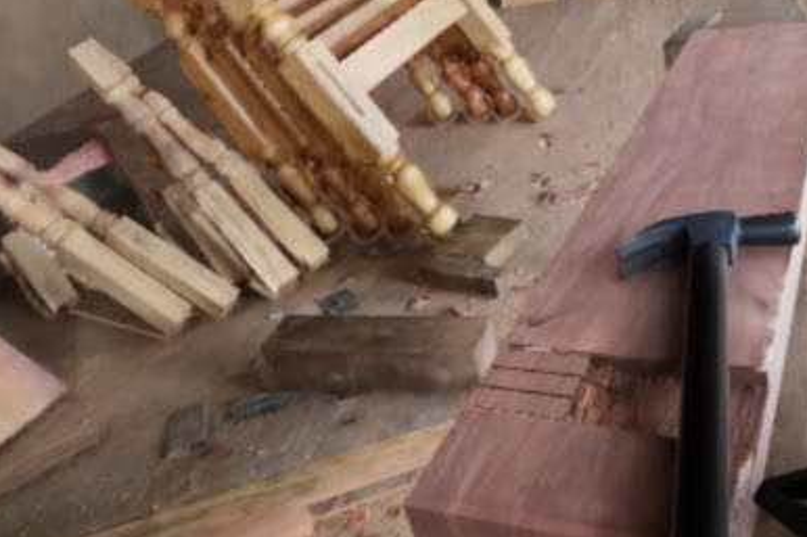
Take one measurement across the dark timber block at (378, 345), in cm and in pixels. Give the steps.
True size ≈ 12.1 cm
Edges: (378, 316), (378, 396)
Apparent size = 396 - 316 = 80 px
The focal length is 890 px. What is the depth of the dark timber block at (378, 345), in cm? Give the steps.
Distance from the camera = focal length × true size / apparent size = 890 × 12.1 / 80 = 134.6 cm
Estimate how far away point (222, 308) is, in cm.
159.5
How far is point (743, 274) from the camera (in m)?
0.63
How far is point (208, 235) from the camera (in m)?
1.75
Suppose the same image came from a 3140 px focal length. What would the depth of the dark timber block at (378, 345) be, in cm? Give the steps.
Distance from the camera = focal length × true size / apparent size = 3140 × 12.1 / 80 = 474.9 cm
